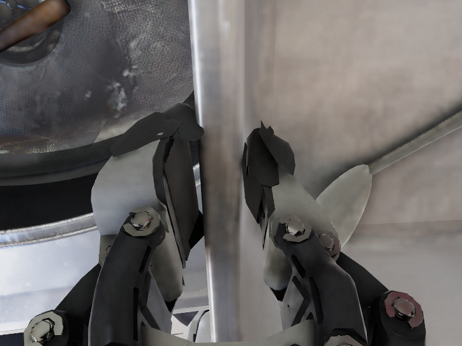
**Question:** Quick sanity check: is the knife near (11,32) closer than 63 cm to the end effector tips? True or false?
**Answer:** true

**Question:** Quick sanity check: is the metal spoon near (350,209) closer than 7 cm to the end effector tips? True or false?
**Answer:** false

